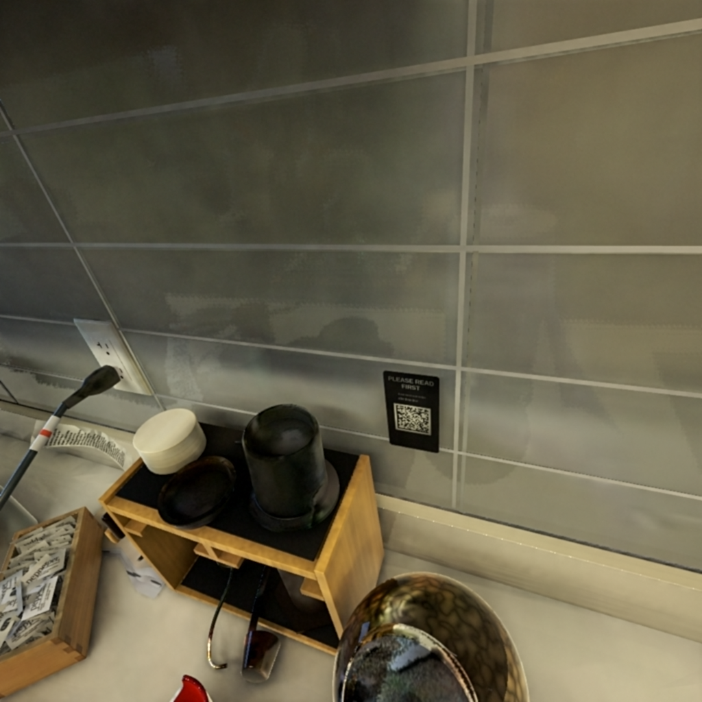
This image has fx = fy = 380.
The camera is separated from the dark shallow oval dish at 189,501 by 0.369 metres.
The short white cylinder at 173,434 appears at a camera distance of 0.403 metres.
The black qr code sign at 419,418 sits 0.366 metres from the camera.
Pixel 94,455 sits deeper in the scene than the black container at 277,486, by 0.377 metres.
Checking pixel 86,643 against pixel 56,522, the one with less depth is pixel 86,643.
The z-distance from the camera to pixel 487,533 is 0.415 metres.
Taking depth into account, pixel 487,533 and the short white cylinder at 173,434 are 0.353 metres apart.
